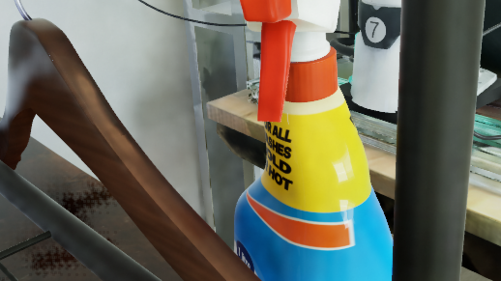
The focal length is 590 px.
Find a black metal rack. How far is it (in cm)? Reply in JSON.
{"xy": [448, 65], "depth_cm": 10.3}
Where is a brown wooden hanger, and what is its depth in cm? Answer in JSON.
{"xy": [148, 198], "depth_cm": 23.7}
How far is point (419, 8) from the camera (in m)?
0.101
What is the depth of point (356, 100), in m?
0.835
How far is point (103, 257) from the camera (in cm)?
26.5
